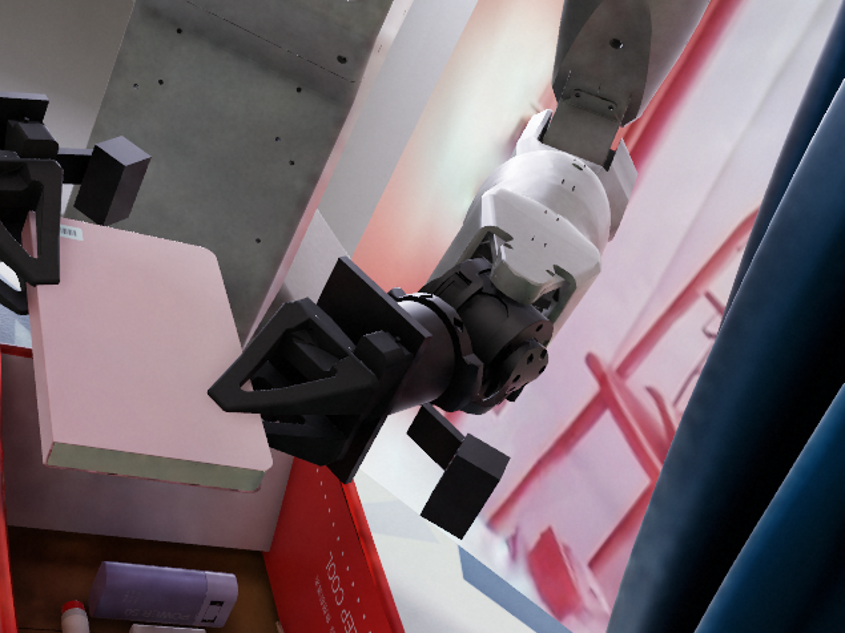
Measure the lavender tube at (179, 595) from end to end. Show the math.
Real size: about 8.8 cm
Endpoints: (90, 588), (236, 600)
Size in the image = sqrt((236 - 90)^2 + (600 - 588)^2) = 146 px
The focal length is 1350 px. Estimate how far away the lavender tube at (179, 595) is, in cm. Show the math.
Depth = focal length * real size / size in the image = 1350 * 8.8 / 146 = 81.4 cm
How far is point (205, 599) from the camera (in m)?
0.809
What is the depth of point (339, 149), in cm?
114.7
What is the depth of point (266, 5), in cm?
95.1
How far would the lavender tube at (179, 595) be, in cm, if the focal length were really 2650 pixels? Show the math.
Depth = focal length * real size / size in the image = 2650 * 8.8 / 146 = 159.7 cm
